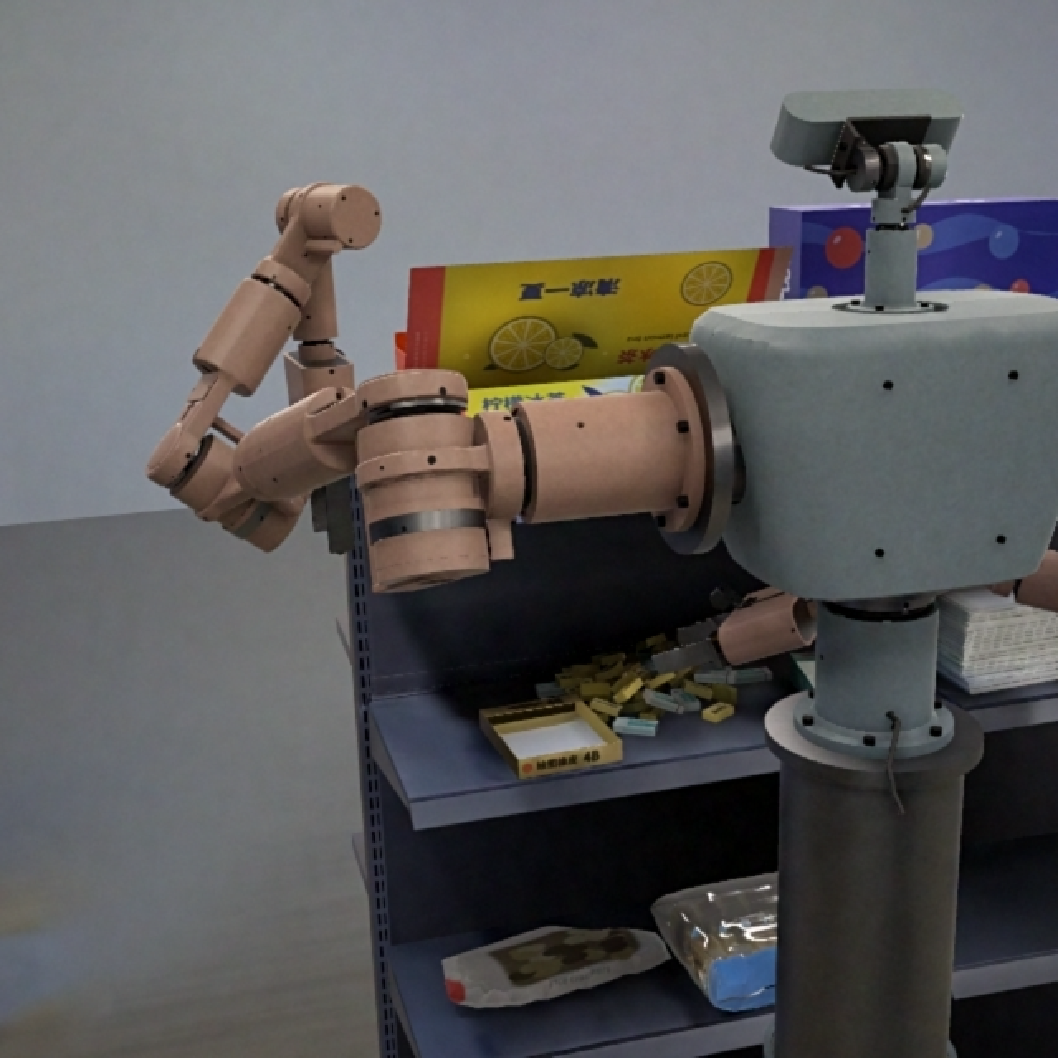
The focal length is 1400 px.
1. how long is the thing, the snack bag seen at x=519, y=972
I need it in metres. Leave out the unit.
0.28
